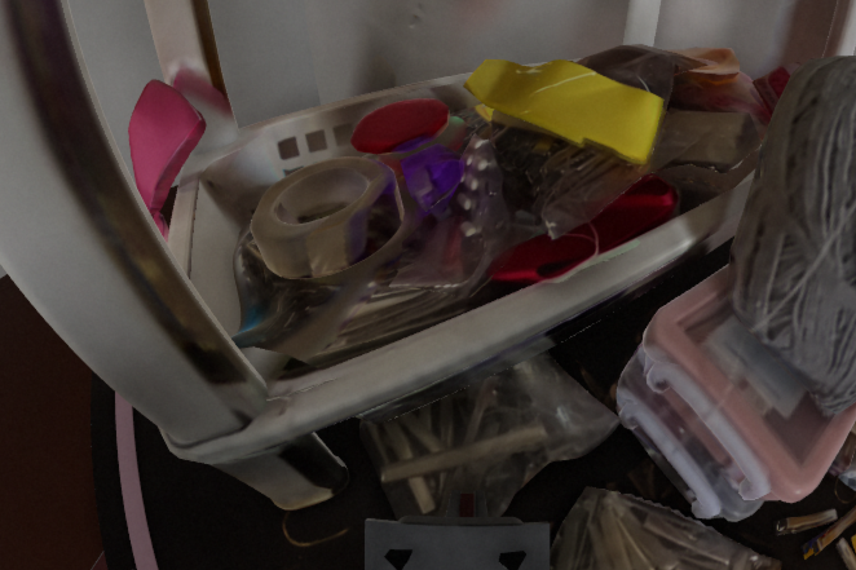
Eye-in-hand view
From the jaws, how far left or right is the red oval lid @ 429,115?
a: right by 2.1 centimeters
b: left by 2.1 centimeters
b
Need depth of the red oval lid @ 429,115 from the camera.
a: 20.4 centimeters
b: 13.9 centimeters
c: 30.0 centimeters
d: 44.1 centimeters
a
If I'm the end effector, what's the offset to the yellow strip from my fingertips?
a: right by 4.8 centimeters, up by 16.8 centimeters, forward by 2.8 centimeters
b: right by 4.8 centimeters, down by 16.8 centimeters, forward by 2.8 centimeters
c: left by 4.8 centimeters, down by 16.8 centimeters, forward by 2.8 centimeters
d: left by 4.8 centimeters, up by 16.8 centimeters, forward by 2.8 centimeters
a
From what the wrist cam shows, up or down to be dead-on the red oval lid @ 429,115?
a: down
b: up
b
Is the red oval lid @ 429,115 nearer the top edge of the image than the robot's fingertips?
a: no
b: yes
b
